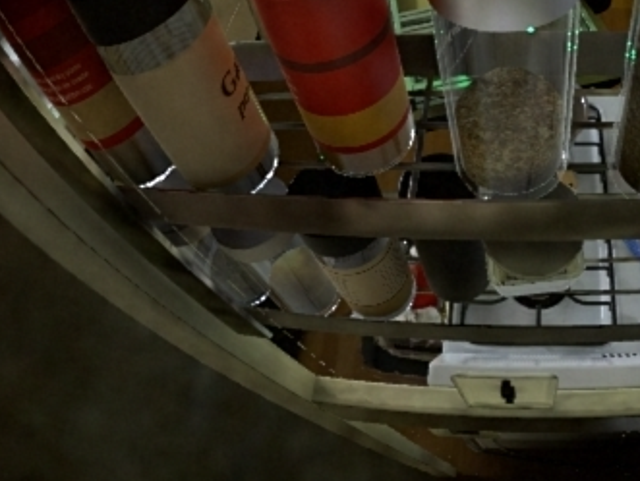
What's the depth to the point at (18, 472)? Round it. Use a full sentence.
The z-distance from the camera to the point at (18, 472) is 26 cm.
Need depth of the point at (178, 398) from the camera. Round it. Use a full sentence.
The point at (178, 398) appears at a camera distance of 41 cm.
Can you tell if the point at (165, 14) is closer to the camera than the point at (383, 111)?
Yes.
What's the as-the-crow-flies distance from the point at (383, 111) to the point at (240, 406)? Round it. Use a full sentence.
The point at (383, 111) and the point at (240, 406) are 39 cm apart.
